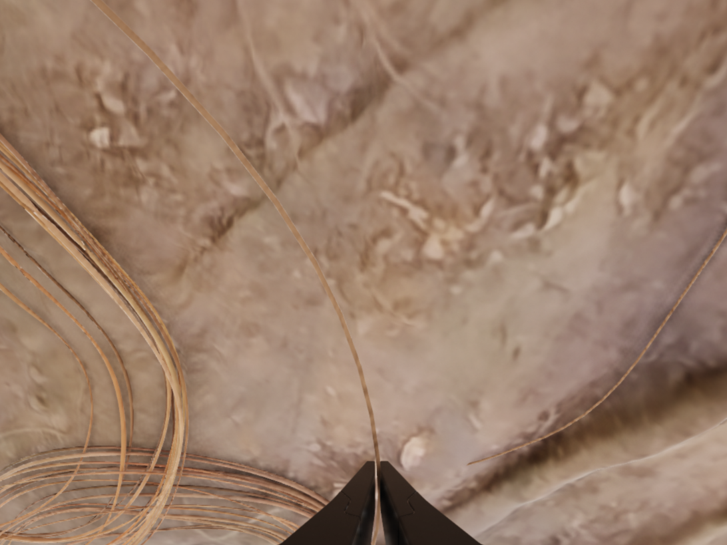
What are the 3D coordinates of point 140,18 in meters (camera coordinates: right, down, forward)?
(-0.146, -0.167, 0.214)

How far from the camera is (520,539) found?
1.338 feet

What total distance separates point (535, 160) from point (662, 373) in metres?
0.271

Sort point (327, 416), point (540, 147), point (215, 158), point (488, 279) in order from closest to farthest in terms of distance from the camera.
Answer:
point (540, 147)
point (215, 158)
point (488, 279)
point (327, 416)

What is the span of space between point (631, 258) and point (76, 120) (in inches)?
18.29

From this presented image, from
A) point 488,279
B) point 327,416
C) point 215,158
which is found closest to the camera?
point 215,158

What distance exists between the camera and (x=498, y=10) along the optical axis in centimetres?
18.5

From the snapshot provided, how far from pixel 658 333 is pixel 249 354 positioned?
0.385m

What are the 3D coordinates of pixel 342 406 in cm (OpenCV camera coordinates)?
(-2.0, 14.2, 32.4)

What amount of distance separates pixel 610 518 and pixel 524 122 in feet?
1.597

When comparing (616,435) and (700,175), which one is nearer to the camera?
(700,175)

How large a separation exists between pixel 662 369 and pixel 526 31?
1.114 ft

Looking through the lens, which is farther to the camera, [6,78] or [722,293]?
[722,293]

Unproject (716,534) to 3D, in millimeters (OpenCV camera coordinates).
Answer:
(442, 328, 365)

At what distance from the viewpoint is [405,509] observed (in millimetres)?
100

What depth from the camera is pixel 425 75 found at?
0.642 ft

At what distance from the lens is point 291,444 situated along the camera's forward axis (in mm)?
349

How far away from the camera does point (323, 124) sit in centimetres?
22.4

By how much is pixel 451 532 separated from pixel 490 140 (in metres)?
0.224

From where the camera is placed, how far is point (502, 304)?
27.1cm

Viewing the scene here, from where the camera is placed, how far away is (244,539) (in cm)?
40.9

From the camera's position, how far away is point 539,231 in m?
0.241

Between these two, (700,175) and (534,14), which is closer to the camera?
(534,14)
